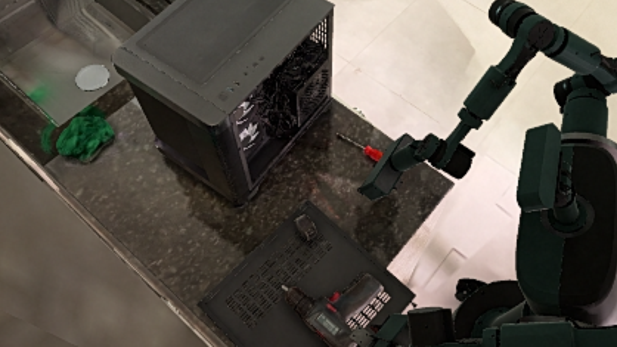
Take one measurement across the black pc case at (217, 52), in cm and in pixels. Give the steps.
Actual span ≈ 45.1 cm
Edges: (166, 8), (306, 129)
Span in the image = sqrt((306 - 166)^2 + (129 - 8)^2) = 185 px
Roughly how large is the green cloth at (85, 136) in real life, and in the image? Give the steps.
Actual span ≈ 12.4 cm
Edges: (67, 156), (103, 119)
Span in the image = sqrt((103 - 67)^2 + (156 - 119)^2) = 52 px
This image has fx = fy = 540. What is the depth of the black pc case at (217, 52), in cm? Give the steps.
Distance = focal length * actual span / span in the image = 540 * 45.1 / 185 = 131.6 cm
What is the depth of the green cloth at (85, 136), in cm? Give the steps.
Distance = focal length * actual span / span in the image = 540 * 12.4 / 52 = 128.8 cm
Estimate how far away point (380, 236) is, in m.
1.292
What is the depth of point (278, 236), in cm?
127.6
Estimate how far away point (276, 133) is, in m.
1.367
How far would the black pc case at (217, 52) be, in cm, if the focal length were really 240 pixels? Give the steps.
Distance = focal length * actual span / span in the image = 240 * 45.1 / 185 = 58.5 cm
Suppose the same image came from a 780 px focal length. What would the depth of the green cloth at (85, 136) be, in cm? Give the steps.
Distance = focal length * actual span / span in the image = 780 * 12.4 / 52 = 186.0 cm
